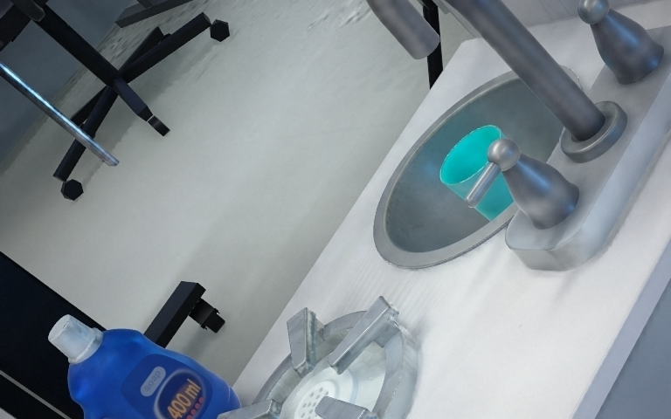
The spot at pixel [222, 404] and the faucet handle at [613, 40] differ in depth, and the closer of them is the faucet handle at [613, 40].
The spot at pixel [48, 353] and the spot at pixel [605, 47] differ in depth, and the closer of them is the spot at pixel [605, 47].
The spot at pixel [59, 400] and the spot at pixel [587, 136] differ in depth, and the closer of them is the spot at pixel [587, 136].
Seen from the camera, the spot at pixel [513, 258] lies at a depth of 24.5 in.
The camera sees the spot at pixel [529, 302] at a depth of 23.1 in.
Measured in 3D, the distance from the spot at pixel [48, 353] to the spot at pixel [605, 47] is 21.3 in.
The direct distance between the spot at pixel [529, 302] and the spot at pixel [587, 136] works out to 3.7 in.
The segment joining the faucet handle at [613, 40] and the spot at pixel [513, 258] has a length of 5.0 in.
